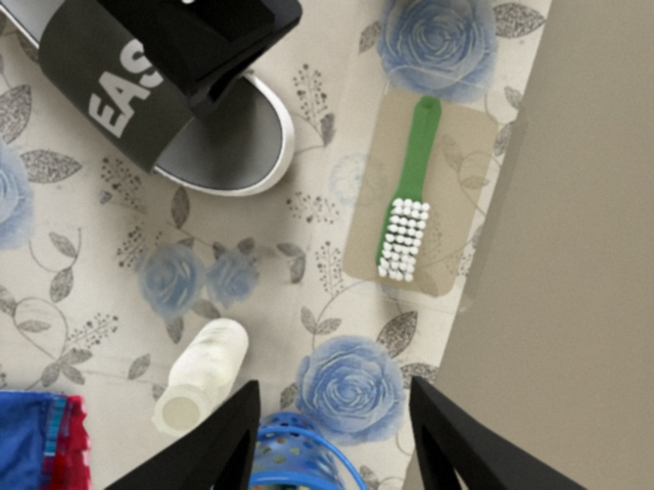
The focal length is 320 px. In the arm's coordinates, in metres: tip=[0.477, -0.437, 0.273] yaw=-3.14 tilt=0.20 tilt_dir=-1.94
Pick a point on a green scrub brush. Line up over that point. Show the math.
Green scrub brush: pixel (413, 178)
Where the gripper would land: (317, 275)
Gap right in the picture: about 0.079 m
Gap up in the picture: about 0.084 m
Picture right, in the arm's axes = (cos(yaw), sin(yaw)) = (cos(-3.14), sin(-3.14)) = (-1.000, -0.002)
Picture up, in the arm's axes = (-sin(yaw), cos(yaw)) = (0.002, -1.000)
Move = gap right * picture right + gap up * picture up = 0.079 * (-1.000, -0.002) + 0.084 * (0.002, -1.000) = (-0.079, -0.084) m
Target = tip + move = (0.477, -0.437) + (-0.079, -0.084) = (0.398, -0.521) m
Distance to move = sqrt((-0.079)^2 + (-0.084)^2) = 0.115 m
Lined up already (within 0.02 m)? 0.115 >= 0.02, so no
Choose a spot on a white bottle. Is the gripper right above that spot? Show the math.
White bottle: pixel (221, 337)
Where the gripper would land: (317, 275)
Gap right in the picture: about -0.075 m
Gap up in the picture: about -0.039 m
Picture right, in the arm's axes = (cos(yaw), sin(yaw)) = (cos(-3.14), sin(-3.14)) = (-1.000, -0.002)
Picture up, in the arm's axes = (-sin(yaw), cos(yaw)) = (0.002, -1.000)
Move = gap right * picture right + gap up * picture up = -0.075 * (-1.000, -0.002) + (-0.039) * (0.002, -1.000) = (0.075, 0.039) m
Target = tip + move = (0.477, -0.437) + (0.075, 0.039) = (0.552, -0.398) m
Distance to move = sqrt(0.075^2 + 0.039^2) = 0.085 m
Lined up (within 0.02 m)? 0.085 >= 0.02, so no
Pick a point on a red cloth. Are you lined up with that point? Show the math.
Red cloth: pixel (68, 477)
Where the gripper would land: (317, 275)
Gap right in the picture: about -0.229 m
Gap up in the picture: about -0.187 m
Picture right, in the arm's axes = (cos(yaw), sin(yaw)) = (cos(-3.14), sin(-3.14)) = (-1.000, -0.002)
Picture up, in the arm's axes = (-sin(yaw), cos(yaw)) = (0.002, -1.000)
Move = gap right * picture right + gap up * picture up = -0.229 * (-1.000, -0.002) + (-0.187) * (0.002, -1.000) = (0.229, 0.187) m
Target = tip + move = (0.477, -0.437) + (0.229, 0.187) = (0.706, -0.250) m
Distance to move = sqrt(0.229^2 + 0.187^2) = 0.296 m
Lined up (within 0.02 m)? 0.296 >= 0.02, so no
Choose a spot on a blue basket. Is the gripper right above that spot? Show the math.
Blue basket: pixel (316, 448)
Where the gripper would land: (317, 275)
Gap right in the picture: about -0.003 m
Gap up in the picture: about -0.126 m
Picture right, in the arm's axes = (cos(yaw), sin(yaw)) = (cos(-3.14), sin(-3.14)) = (-1.000, -0.002)
Picture up, in the arm's axes = (-sin(yaw), cos(yaw)) = (0.002, -1.000)
Move = gap right * picture right + gap up * picture up = -0.003 * (-1.000, -0.002) + (-0.126) * (0.002, -1.000) = (0.003, 0.126) m
Target = tip + move = (0.477, -0.437) + (0.003, 0.126) = (0.480, -0.311) m
Distance to move = sqrt(0.003^2 + 0.126^2) = 0.126 m
Lined up (within 0.02 m)? 0.126 >= 0.02, so no
